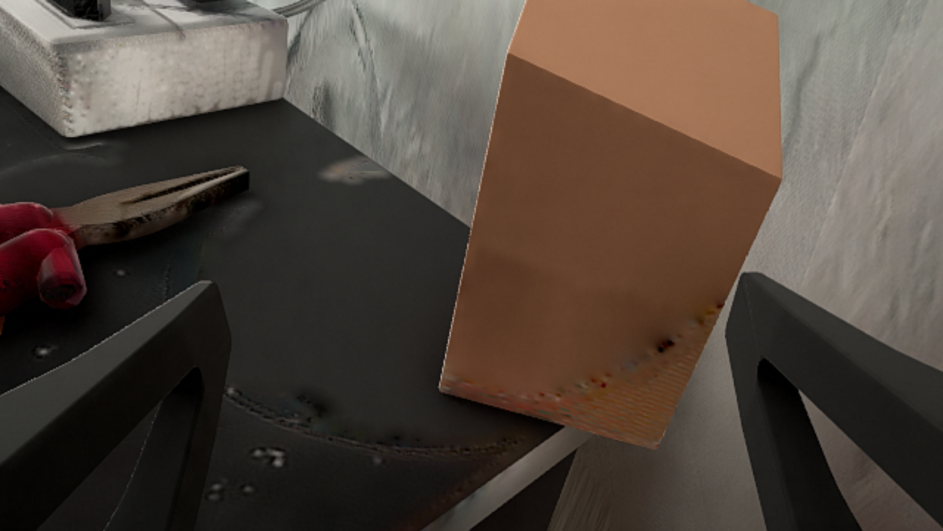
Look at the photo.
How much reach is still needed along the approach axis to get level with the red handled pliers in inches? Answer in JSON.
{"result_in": 3.2}
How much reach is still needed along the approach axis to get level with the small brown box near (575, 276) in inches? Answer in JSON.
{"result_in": 2.2}
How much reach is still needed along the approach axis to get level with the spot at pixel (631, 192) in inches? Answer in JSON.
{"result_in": 2.2}
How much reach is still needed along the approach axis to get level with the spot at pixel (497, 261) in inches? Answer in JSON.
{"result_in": 2.4}
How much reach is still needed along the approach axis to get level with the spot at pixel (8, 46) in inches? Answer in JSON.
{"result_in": 8.0}
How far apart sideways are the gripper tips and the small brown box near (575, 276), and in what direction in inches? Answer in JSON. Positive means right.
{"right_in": 1.0}
